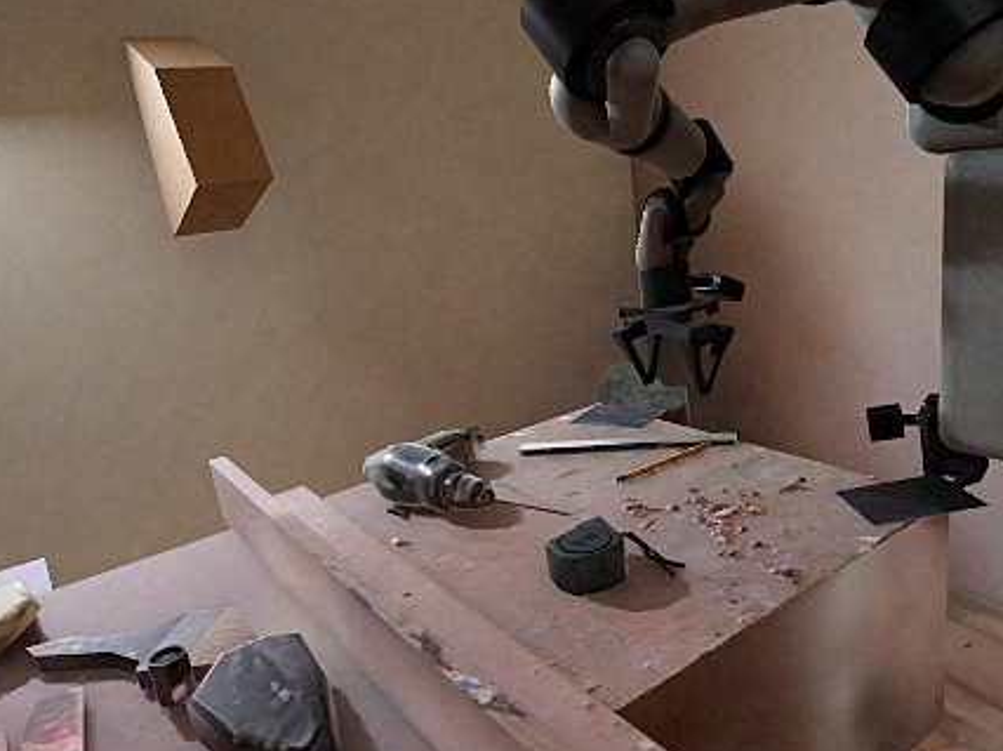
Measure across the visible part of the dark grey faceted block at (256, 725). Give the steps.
Actual span ≈ 10.5 cm
Edges: (204, 747), (331, 696)
Span in the image = √((331 − 204)² + (747 − 696)²) = 137 px
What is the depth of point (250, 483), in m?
0.892
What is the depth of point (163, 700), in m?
0.645
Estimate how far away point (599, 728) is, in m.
0.549
